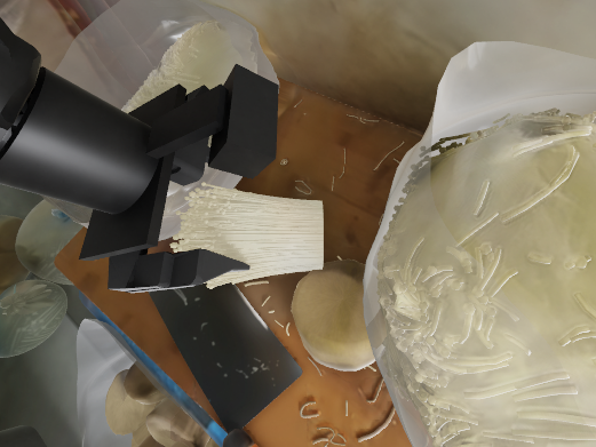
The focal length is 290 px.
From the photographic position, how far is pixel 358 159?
12.95 inches

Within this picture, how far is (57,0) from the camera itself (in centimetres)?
42.9

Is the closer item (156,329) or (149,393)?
(156,329)

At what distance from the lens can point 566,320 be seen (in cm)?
11.9

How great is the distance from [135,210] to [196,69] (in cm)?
23.0

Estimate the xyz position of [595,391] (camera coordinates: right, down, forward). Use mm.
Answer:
(131, 74, 122)

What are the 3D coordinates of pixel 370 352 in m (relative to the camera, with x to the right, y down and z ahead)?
(0.058, 0.100, 0.230)

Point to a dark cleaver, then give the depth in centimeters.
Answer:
(231,342), 28.7 centimeters

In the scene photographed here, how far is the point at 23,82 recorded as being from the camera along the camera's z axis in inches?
4.42

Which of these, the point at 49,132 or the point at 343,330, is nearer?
the point at 49,132

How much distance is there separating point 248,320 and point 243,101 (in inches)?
8.78

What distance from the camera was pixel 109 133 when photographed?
14.4 cm

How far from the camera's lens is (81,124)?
0.443 feet

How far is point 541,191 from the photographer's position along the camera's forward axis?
0.428ft

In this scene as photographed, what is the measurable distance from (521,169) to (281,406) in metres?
0.26

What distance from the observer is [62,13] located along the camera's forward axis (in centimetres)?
43.2

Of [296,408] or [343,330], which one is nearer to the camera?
[343,330]

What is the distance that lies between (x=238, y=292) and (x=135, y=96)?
0.27m
